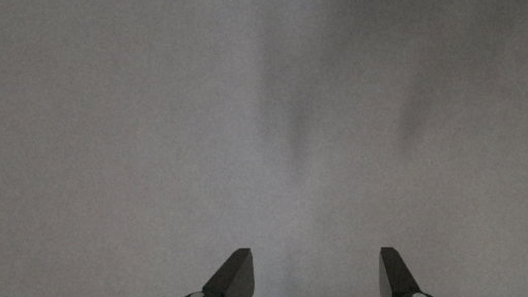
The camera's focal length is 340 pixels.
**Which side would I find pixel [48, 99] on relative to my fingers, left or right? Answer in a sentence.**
In the photo, pixel [48, 99] is found to the left of the gripper.

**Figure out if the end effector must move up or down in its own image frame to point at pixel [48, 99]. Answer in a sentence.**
Judging by the wrist camera, the tool tip reaches alignment with pixel [48, 99] by moving up.

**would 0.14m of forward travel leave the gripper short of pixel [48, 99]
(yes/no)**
No.

